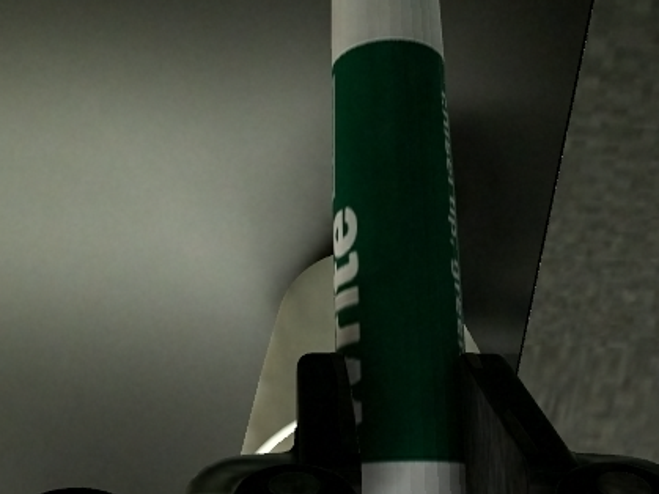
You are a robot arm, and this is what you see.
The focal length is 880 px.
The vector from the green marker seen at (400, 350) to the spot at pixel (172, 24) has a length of 19.7 centimeters.
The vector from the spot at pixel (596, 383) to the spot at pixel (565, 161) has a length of 34.4 centimeters.
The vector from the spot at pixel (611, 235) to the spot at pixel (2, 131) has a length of 97.5 centimeters.
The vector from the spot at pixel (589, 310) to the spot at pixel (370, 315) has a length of 113.2 centimeters.
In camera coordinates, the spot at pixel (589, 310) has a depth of 120.0 centimeters.
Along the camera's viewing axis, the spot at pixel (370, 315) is 12.4 centimeters out.
